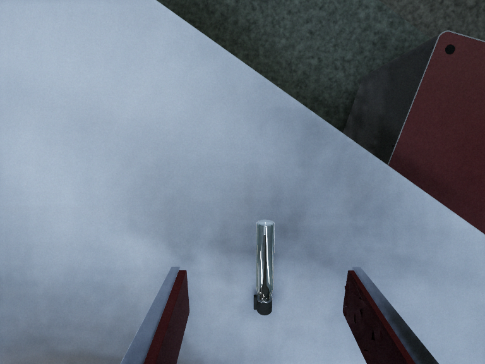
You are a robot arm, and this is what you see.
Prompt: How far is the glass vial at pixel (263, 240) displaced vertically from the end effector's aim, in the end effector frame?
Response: To bring the jaws onto the glass vial at pixel (263, 240) vertically in the wrist view, the gripper should travel 1.3 centimetres up.

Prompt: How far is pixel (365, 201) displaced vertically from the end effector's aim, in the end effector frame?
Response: To bring the jaws onto pixel (365, 201) vertically in the wrist view, the gripper should travel 3.0 centimetres up.

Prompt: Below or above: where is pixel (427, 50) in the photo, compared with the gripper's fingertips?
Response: Pixel (427, 50) appears above the gripper's fingertips in the photo.

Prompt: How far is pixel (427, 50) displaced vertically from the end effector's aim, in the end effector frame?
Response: To bring the jaws onto pixel (427, 50) vertically in the wrist view, the gripper should travel 14.2 centimetres up.

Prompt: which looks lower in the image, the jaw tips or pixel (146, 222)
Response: The jaw tips are lower in the image.

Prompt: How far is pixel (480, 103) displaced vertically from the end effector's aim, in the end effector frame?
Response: To bring the jaws onto pixel (480, 103) vertically in the wrist view, the gripper should travel 7.4 centimetres up.

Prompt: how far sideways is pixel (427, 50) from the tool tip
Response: To be in line with pixel (427, 50), the fingertips should slide 24.1 centimetres to the right.

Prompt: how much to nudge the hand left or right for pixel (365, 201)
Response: Taken left-right from the claw, pixel (365, 201) is located 5.0 centimetres to the right.

